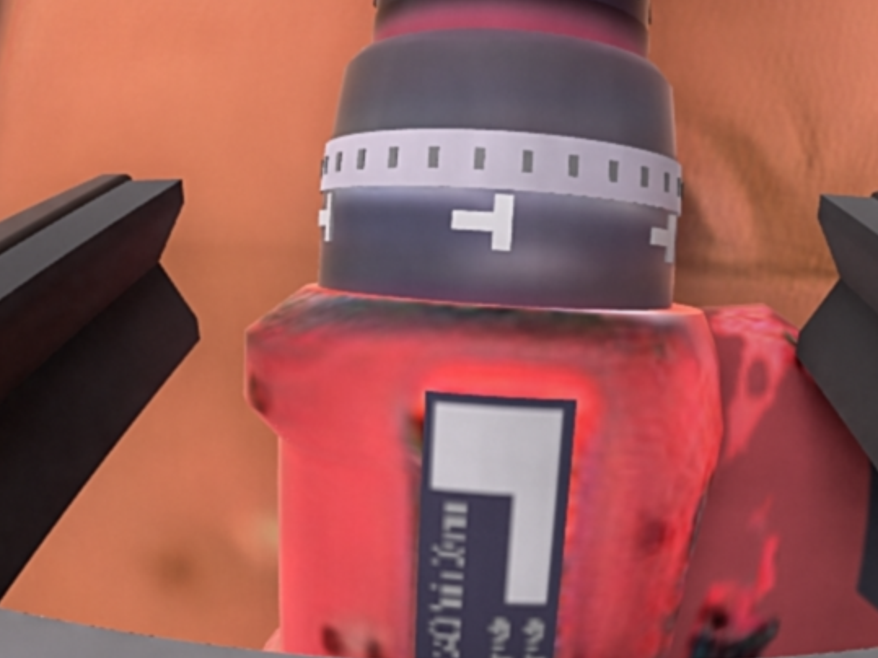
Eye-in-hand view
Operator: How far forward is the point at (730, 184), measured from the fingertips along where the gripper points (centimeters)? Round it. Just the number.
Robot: 4
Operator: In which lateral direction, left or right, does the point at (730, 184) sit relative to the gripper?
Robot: right
